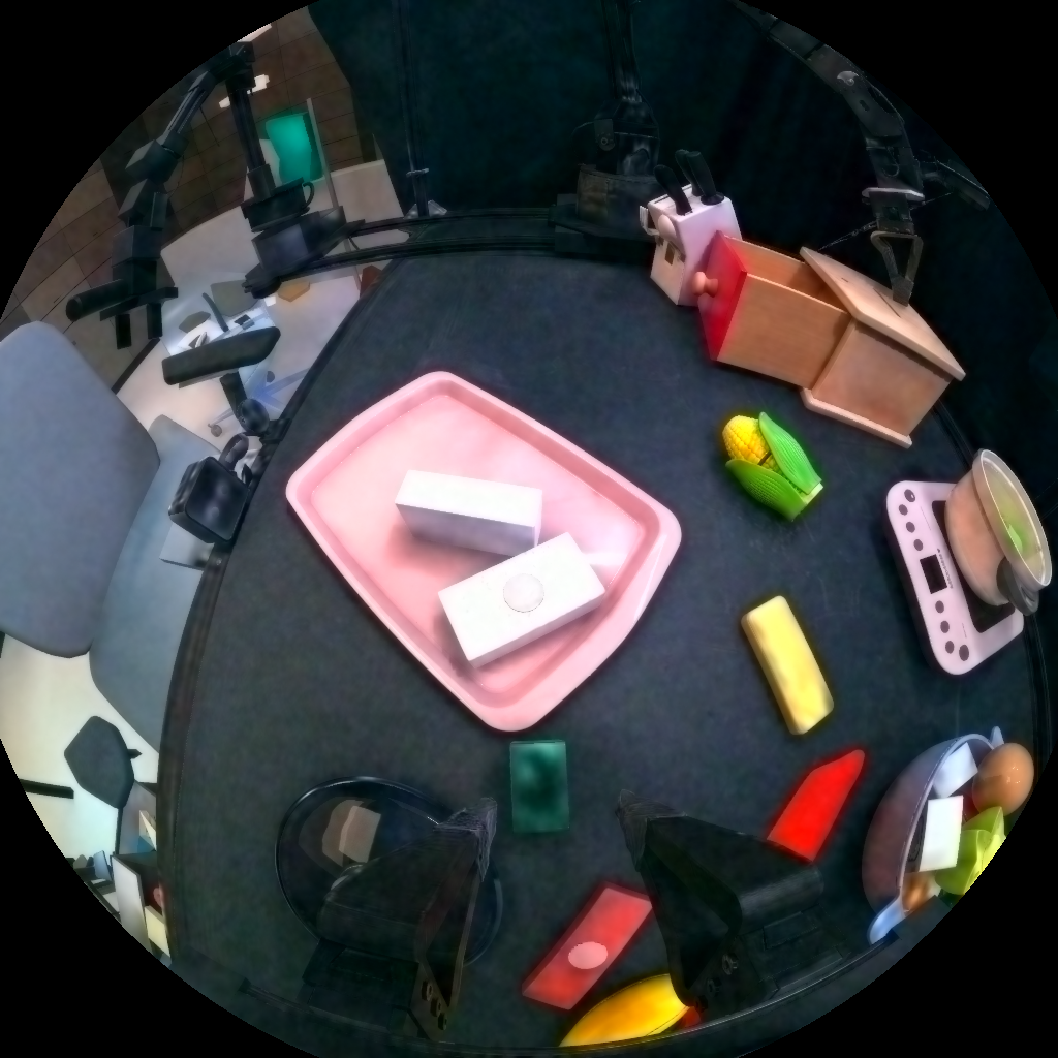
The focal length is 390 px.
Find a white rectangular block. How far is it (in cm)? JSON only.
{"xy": [499, 512], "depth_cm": 18.1}
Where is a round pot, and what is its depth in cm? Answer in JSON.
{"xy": [962, 511], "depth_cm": 15.6}
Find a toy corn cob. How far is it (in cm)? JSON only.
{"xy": [786, 452], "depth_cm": 19.6}
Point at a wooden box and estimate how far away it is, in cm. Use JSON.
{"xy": [847, 367], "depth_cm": 23.5}
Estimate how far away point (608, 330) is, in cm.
32.7
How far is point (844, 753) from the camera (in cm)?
14.8
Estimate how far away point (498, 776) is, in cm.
15.7
